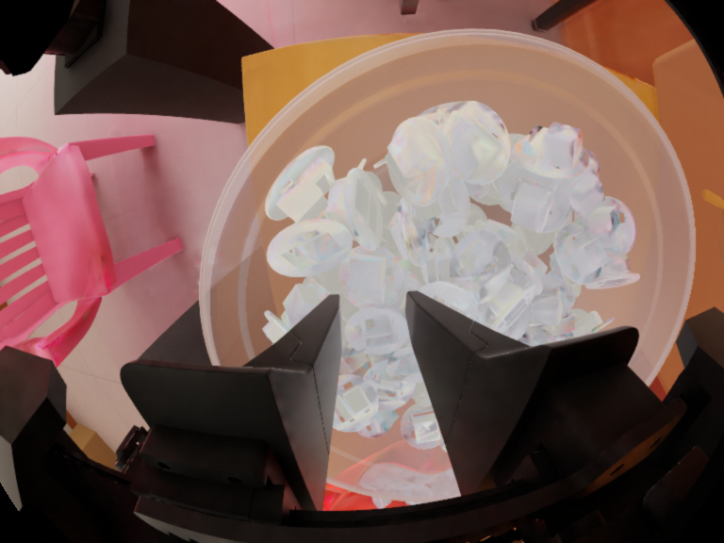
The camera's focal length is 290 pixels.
- Depth-wise, the point at (466, 326) or the pink armchair at (74, 259): which comes first?
- The point at (466, 326).
- Distance of the point at (451, 337) from the lens, in millimetres?
- 69 mm.
- Compute the depth of the point at (63, 403) in camera coordinates. (Unit: millimetres)
- 25 mm.
